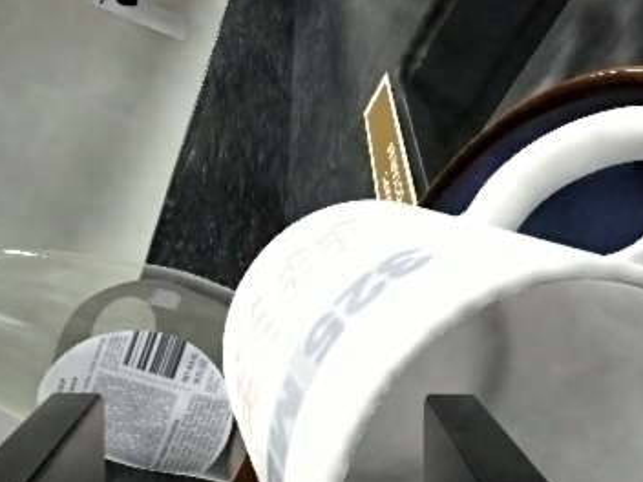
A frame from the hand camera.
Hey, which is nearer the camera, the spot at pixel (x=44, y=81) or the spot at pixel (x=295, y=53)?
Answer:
the spot at pixel (x=44, y=81)
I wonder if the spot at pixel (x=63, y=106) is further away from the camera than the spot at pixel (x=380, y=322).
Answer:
yes
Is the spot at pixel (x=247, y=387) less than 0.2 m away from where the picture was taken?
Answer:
yes
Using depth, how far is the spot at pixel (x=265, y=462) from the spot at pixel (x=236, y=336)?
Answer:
0.045 m
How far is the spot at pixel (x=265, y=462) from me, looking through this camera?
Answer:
0.123 m
